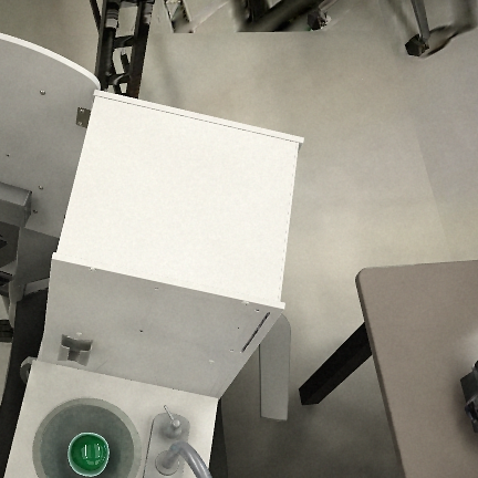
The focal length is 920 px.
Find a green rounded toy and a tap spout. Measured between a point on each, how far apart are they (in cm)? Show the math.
Green rounded toy: pixel (83, 449), depth ≈ 139.5 cm
Tap spout: pixel (169, 458), depth ≈ 132.5 cm
Difference in the image plane ≈ 13.1 cm
Depth difference = 139.5 − 132.5 = 7.0 cm
Distance = √(difference in the image plane² + depth difference²) = √(13.1² + 7.0²) = 14.9 cm
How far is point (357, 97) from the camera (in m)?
2.865
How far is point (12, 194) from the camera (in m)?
1.509
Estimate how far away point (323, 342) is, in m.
2.492
